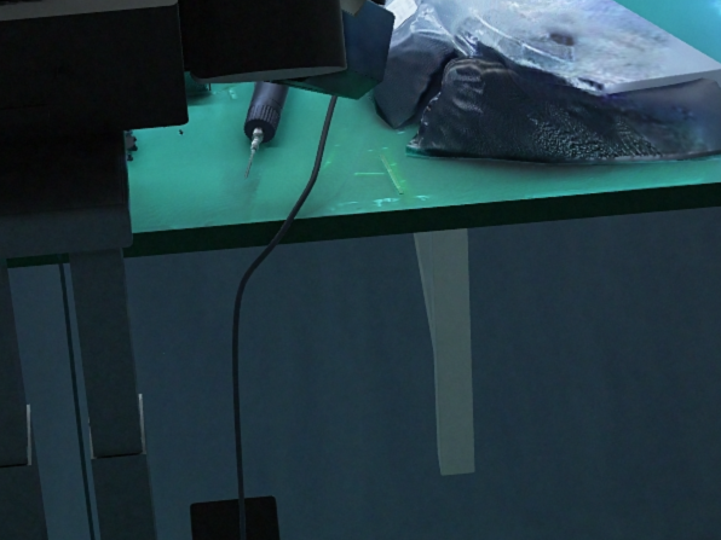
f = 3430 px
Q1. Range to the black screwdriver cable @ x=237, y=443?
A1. 11.7 ft.

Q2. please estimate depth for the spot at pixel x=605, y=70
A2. 10.9 ft.

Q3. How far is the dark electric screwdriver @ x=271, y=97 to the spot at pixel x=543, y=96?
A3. 0.9 ft.

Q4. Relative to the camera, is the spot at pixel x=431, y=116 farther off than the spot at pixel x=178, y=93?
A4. Yep.

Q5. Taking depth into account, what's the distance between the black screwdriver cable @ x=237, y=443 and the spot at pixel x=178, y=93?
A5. 3.1 ft.

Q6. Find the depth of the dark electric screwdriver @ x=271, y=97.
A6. 11.1 ft.

